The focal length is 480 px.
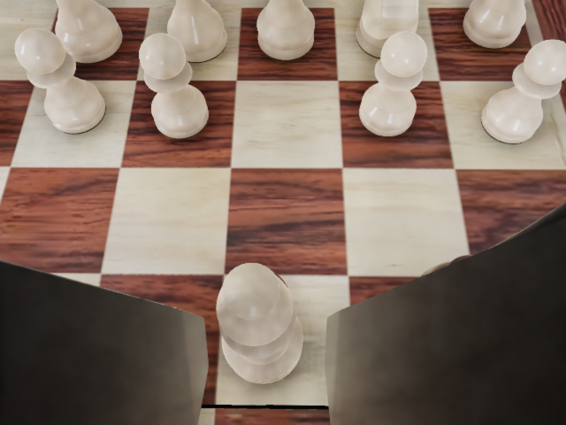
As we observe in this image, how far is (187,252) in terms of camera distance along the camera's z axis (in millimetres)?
120

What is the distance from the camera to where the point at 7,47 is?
0.150 metres

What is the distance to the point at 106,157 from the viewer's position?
0.433ft

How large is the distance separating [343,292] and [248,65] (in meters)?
0.075

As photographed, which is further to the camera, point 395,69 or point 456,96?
point 456,96

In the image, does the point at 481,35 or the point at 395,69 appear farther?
the point at 481,35

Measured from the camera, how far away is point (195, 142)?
0.440ft

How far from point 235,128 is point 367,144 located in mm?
37

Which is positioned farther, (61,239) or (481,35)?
(481,35)

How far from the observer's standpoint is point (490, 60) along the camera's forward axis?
14.6 cm

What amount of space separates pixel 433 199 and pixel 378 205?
0.015m

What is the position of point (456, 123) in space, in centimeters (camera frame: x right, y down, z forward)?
(4.9, -2.5, 13.6)

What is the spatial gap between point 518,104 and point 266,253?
0.076 metres

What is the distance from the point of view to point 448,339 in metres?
0.027

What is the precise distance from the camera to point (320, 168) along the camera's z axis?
130mm

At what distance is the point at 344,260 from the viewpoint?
0.119 meters

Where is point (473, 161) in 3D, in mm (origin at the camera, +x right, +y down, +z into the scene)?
(52, -14, 131)
